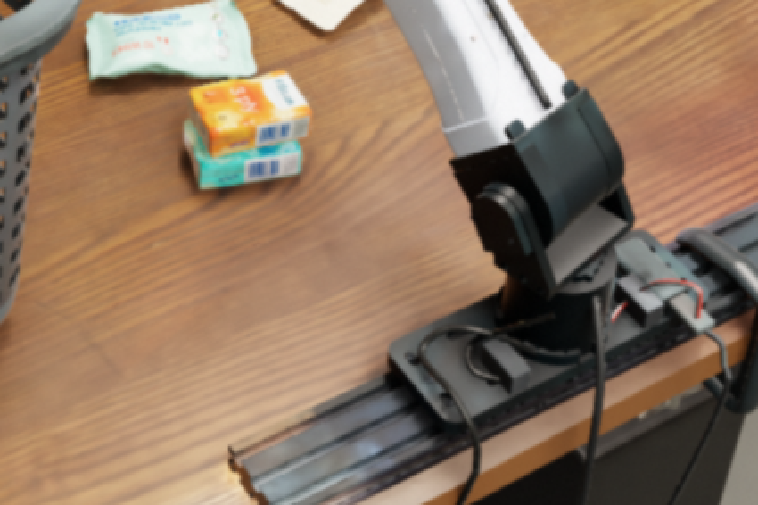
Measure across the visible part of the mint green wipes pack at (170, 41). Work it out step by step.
Actual span ≈ 11.6 cm
Edges: (89, 47), (249, 37)
Span in pixels = sqrt((249 - 89)^2 + (47 - 37)^2) = 160 px
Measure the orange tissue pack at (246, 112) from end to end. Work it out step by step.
Actual span ≈ 7.6 cm
Edges: (194, 124), (304, 100)
Span in pixels = sqrt((304 - 194)^2 + (124 - 100)^2) = 113 px
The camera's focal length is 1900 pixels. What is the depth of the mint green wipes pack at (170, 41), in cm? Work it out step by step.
Depth = focal length * actual span / span in pixels = 1900 * 11.6 / 160 = 137.8 cm
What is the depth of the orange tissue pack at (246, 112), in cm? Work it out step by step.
Depth = focal length * actual span / span in pixels = 1900 * 7.6 / 113 = 127.8 cm
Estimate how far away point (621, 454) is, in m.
1.53
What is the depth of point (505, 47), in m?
1.06
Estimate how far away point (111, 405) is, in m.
1.13
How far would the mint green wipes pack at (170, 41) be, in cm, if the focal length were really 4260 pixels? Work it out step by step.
Depth = focal length * actual span / span in pixels = 4260 * 11.6 / 160 = 308.9 cm
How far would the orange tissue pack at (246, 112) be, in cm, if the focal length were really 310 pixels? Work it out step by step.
Depth = focal length * actual span / span in pixels = 310 * 7.6 / 113 = 20.8 cm
